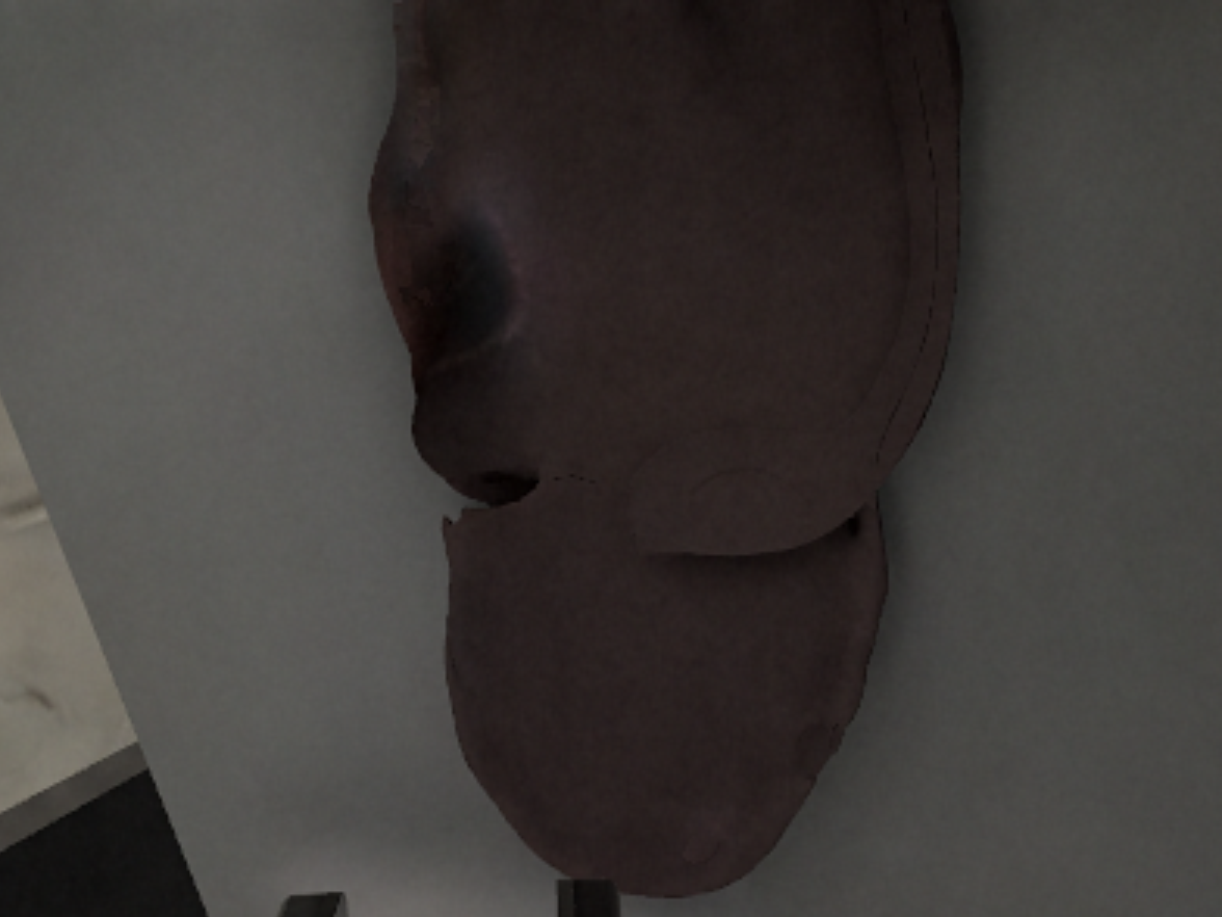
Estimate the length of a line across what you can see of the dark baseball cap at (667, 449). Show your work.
True size ≈ 12.4 cm
Edge pixels: (417, 449), (907, 449)
Apparent size = 907 - 417 = 490 px
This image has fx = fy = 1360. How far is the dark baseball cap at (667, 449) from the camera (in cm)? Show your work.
Distance from the camera = focal length · true size / apparent size = 1360 · 12.4 / 490 = 34.4 cm
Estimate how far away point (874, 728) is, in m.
0.35
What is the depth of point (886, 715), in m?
0.35
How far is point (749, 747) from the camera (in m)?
0.35
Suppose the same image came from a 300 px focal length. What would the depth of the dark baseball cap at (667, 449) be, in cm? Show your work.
Distance from the camera = focal length · true size / apparent size = 300 · 12.4 / 490 = 7.6 cm
